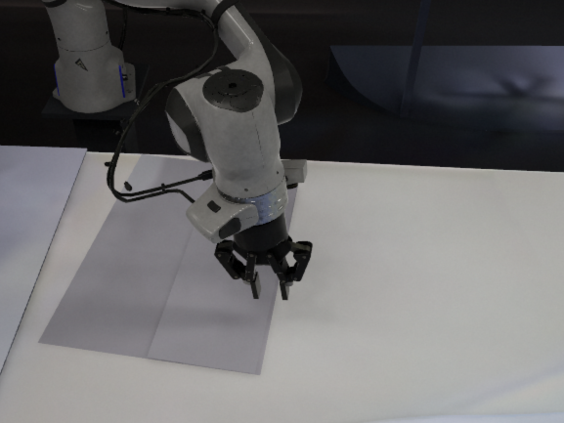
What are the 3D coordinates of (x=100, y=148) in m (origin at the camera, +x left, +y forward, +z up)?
(0.441, 1.502, 0.154)

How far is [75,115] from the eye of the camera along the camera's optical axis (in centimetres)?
136.8

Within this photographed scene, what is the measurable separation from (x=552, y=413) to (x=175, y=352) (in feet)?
1.781

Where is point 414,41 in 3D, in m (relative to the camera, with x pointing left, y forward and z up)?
(-0.537, 2.518, 0.687)

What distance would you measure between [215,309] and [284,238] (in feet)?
0.705

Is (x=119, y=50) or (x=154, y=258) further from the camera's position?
(x=119, y=50)

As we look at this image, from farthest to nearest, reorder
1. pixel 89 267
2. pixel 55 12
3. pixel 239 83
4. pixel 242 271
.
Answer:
pixel 55 12 → pixel 89 267 → pixel 242 271 → pixel 239 83

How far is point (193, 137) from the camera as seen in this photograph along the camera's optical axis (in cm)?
74.2

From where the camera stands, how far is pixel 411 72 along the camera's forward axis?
2609mm

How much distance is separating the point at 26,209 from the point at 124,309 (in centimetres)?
31.5

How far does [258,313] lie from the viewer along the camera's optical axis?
3.194ft

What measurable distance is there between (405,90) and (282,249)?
6.528 feet

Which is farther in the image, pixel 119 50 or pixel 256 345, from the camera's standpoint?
pixel 119 50

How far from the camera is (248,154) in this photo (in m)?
0.706

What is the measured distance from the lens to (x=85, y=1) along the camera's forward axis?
124.7 cm

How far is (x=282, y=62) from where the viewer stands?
79.5cm

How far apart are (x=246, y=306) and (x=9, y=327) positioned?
363 millimetres

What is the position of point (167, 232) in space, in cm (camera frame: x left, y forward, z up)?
(20.4, 110.5, -3.8)

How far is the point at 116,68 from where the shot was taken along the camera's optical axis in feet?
4.456

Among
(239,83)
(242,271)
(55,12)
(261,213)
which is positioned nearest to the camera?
(239,83)

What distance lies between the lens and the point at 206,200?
0.778 metres

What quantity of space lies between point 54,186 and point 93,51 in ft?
1.021

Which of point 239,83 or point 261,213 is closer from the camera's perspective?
point 239,83
